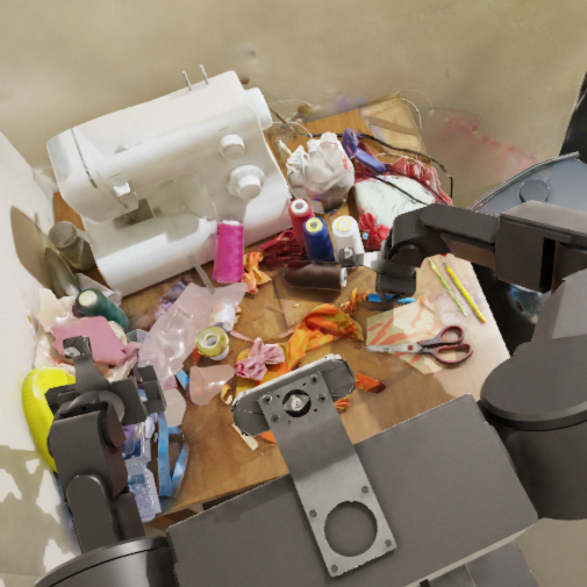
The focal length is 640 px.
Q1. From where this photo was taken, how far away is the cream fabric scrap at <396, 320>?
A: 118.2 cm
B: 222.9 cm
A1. A: 118.2 cm

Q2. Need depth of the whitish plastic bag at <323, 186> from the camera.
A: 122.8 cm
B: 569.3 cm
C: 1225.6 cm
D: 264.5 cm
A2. A: 122.8 cm

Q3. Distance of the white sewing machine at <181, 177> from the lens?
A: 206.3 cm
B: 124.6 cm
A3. B: 124.6 cm

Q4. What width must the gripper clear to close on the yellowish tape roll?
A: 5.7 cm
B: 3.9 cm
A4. A: 5.7 cm

